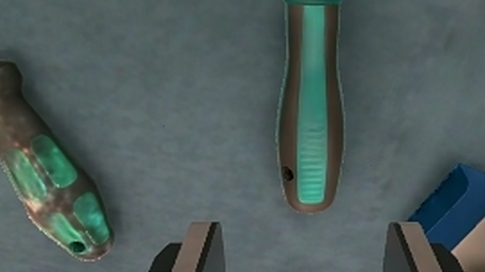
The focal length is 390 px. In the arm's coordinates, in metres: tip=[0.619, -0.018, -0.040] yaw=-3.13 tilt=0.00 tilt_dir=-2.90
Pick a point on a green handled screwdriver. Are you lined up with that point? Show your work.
Green handled screwdriver: at (58, 176)
Where the gripper would land: (302, 173)
Offset right in the image ≈ -0.092 m
Offset up in the image ≈ -0.007 m
Image right, in the arm's axes = (cos(yaw), sin(yaw)) = (cos(-3.13), sin(-3.13)) = (-1.000, -0.012)
Image up, in the arm's axes = (-sin(yaw), cos(yaw)) = (0.012, -1.000)
Move = offset right × image right + offset up × image up = -0.092 × (-1.000, -0.012) + (-0.007) × (0.012, -1.000) = (0.092, 0.008) m
Target = tip + move = (0.619, -0.018) + (0.092, 0.008) = (0.711, -0.010) m
Distance to move = √(0.092² + 0.008²) = 0.092 m
Lined up (within 0.02 m)? 0.092 ≥ 0.02, so no
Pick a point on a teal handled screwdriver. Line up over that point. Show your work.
Teal handled screwdriver: at (305, 85)
Where the gripper would land: (302, 173)
Offset right in the image ≈ 0.001 m
Offset up in the image ≈ 0.031 m
Image right, in the arm's axes = (cos(yaw), sin(yaw)) = (cos(-3.13), sin(-3.13)) = (-1.000, -0.012)
Image up, in the arm's axes = (-sin(yaw), cos(yaw)) = (0.012, -1.000)
Move = offset right × image right + offset up × image up = 0.001 × (-1.000, -0.012) + 0.031 × (0.012, -1.000) = (-0.001, -0.031) m
Target = tip + move = (0.619, -0.018) + (-0.001, -0.031) = (0.618, -0.049) m
Distance to move = √((-0.001)² + (-0.031)²) = 0.031 m
Already lined up (within 0.02 m)? 0.031 ≥ 0.02, so no
